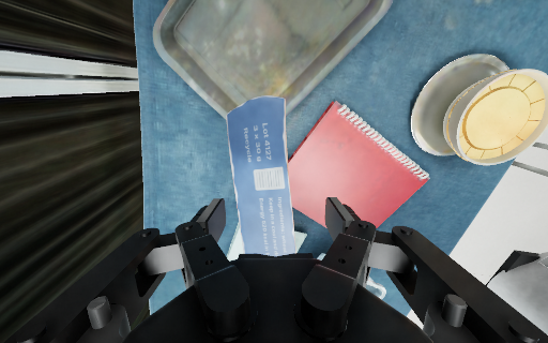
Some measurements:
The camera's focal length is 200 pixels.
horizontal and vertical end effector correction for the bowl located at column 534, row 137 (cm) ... right: 34.1, up: 4.0
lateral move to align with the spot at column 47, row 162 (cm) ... left: 33.0
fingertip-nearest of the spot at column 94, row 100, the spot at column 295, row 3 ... spot at column 295, row 3
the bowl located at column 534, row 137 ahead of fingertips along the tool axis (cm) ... 13.2
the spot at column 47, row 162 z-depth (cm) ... 29.7
